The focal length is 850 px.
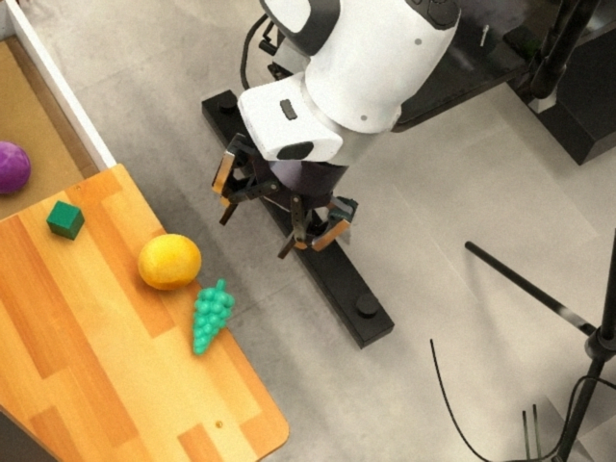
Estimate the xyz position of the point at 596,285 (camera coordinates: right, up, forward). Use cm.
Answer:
(56.0, -10.6, 165.6)

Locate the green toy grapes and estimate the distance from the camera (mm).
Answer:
(205, 316), 924 mm

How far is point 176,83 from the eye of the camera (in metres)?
1.819

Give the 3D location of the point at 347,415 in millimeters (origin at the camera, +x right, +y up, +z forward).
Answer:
(70, -325, 1503)

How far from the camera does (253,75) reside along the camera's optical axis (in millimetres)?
1842

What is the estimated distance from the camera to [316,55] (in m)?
0.702

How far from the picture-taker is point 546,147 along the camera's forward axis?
5.910ft

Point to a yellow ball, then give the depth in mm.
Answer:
[173,256], 922 mm

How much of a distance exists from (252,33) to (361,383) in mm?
900

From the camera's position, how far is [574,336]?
5.256ft

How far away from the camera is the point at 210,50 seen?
1.866 m

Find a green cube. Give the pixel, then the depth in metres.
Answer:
(66,222), 0.968 metres

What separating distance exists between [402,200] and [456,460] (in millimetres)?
522

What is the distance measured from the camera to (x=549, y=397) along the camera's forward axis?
5.062ft

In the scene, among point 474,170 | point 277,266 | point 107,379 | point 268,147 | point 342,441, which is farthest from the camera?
point 474,170

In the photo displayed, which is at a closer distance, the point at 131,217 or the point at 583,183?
the point at 131,217

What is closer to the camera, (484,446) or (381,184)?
(484,446)

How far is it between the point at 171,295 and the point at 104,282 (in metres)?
0.078

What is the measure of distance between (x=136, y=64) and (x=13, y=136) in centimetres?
71.1

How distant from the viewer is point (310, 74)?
2.354 feet
